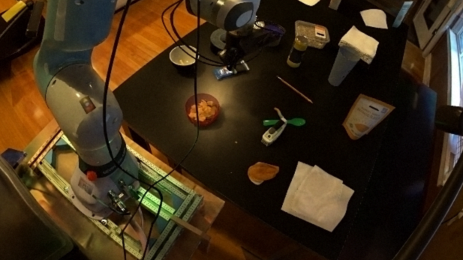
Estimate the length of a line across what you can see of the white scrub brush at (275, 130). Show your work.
Real span: about 10.9 cm
Edges: (263, 143), (286, 120)
Apparent span = sqrt((286 - 263)^2 + (143 - 120)^2) = 33 px
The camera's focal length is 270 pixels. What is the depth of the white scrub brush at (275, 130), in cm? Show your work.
Depth = focal length * real span / apparent span = 270 * 10.9 / 33 = 89.2 cm
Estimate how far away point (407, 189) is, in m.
1.264
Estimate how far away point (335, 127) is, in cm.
101.9
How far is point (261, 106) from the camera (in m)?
0.999
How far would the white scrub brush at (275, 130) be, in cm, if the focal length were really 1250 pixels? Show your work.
Depth = focal length * real span / apparent span = 1250 * 10.9 / 33 = 412.9 cm
